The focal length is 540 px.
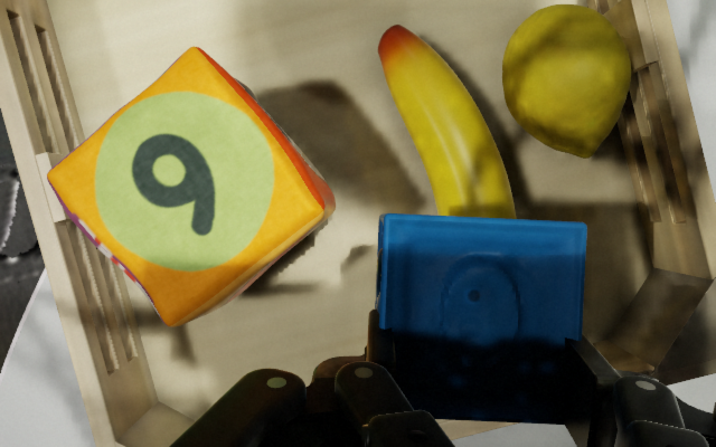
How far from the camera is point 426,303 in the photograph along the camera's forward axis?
14.8cm

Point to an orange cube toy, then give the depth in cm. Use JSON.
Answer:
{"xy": [212, 162], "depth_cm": 20.0}

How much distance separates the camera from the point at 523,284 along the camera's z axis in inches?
5.82

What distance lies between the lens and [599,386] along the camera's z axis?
0.126 metres

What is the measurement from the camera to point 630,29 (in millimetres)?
231

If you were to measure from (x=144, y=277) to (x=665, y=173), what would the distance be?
0.227m

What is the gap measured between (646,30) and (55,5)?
281mm

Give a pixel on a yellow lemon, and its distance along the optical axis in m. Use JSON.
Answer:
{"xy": [553, 57], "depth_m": 0.222}

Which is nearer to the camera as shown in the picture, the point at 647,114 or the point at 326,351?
the point at 647,114

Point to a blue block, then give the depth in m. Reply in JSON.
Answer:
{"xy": [470, 340], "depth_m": 0.147}

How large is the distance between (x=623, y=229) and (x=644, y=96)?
6.8 cm

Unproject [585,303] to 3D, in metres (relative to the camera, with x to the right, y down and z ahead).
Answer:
(0.116, 0.041, 0.277)

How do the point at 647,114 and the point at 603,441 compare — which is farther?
the point at 647,114

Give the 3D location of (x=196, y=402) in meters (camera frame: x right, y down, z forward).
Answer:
(-0.084, 0.094, 0.283)

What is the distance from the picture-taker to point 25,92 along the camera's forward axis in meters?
0.237

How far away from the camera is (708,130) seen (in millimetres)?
277

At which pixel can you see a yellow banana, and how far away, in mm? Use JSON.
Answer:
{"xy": [460, 179], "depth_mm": 242}

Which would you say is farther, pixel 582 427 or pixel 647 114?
pixel 647 114

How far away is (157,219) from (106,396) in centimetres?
9.3

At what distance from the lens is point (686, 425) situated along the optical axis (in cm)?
11.3

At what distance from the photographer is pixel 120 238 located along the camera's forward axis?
20.3cm
